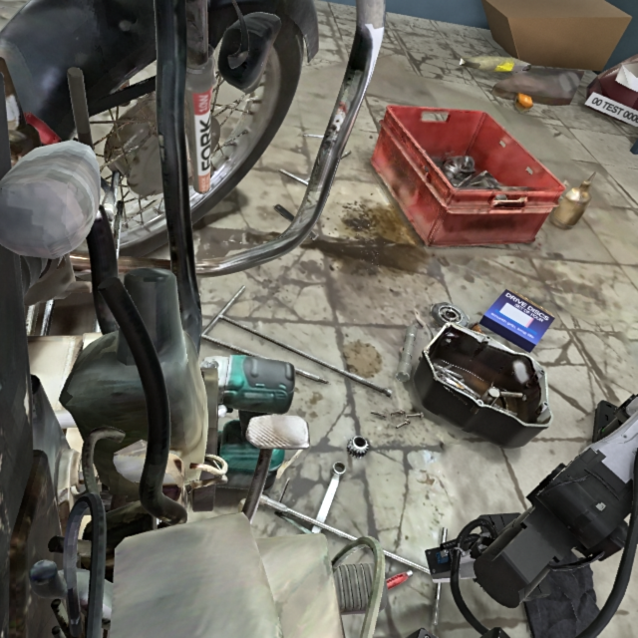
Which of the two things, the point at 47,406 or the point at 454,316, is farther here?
the point at 454,316

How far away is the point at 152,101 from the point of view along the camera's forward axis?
790mm

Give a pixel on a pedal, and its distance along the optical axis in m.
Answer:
[271, 429], 0.500 m

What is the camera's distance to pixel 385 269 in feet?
3.991

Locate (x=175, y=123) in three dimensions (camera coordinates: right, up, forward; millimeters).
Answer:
(-129, 177, 462)

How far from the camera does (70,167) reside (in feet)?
0.450

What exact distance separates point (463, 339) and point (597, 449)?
1.547 feet

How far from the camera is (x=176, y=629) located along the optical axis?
3.18 inches

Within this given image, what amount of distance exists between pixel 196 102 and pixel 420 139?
104.6 centimetres

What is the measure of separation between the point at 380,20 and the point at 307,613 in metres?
0.461

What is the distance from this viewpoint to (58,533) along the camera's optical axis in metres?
0.217

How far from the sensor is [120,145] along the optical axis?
0.801 meters

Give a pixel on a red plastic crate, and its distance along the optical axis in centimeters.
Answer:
[533, 196], 129.8 centimeters

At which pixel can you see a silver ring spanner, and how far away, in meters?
(327, 500), 0.783 meters

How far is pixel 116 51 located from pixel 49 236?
1.772 ft

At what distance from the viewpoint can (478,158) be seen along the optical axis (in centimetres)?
160.2

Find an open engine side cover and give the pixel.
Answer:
(493, 371)

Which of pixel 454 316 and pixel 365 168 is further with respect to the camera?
pixel 365 168

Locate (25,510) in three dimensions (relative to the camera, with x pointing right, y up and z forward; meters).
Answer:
(-0.103, -0.067, 0.179)

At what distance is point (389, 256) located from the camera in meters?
1.255

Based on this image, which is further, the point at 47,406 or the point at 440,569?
the point at 440,569
